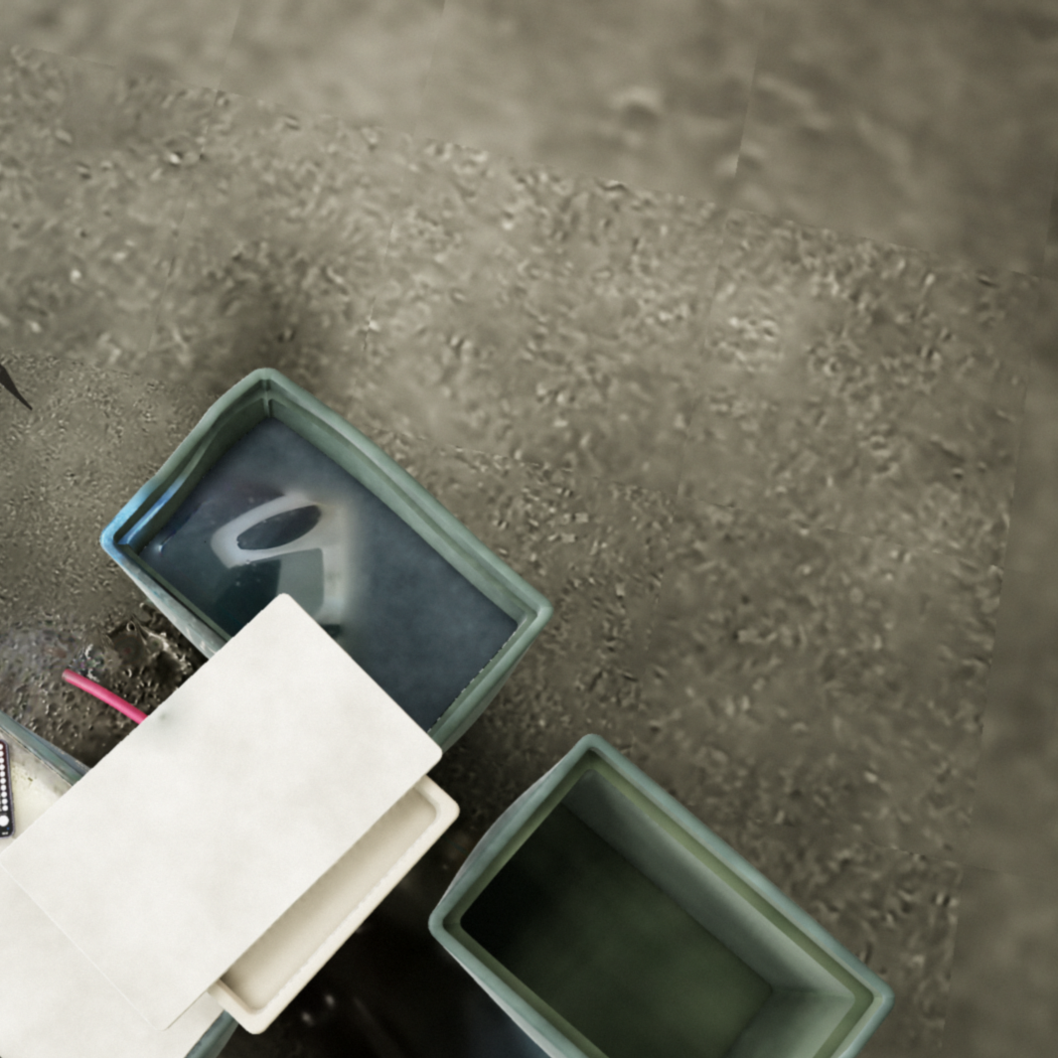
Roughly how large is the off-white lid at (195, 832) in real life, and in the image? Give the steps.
True span ~ 56.0 cm
Edges: (78, 947), (363, 669)
Span in pixels = sqrt((363 - 78)**2 + (947 - 669)**2) = 398 px
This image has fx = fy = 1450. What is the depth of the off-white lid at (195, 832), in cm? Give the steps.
Depth = focal length * true span / span in pixels = 1450 * 56.0 / 398 = 204.0 cm
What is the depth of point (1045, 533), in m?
2.829
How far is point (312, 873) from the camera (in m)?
2.067
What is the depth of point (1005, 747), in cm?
273.8
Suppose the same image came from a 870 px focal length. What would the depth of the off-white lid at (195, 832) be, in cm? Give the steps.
Depth = focal length * true span / span in pixels = 870 * 56.0 / 398 = 122.4 cm
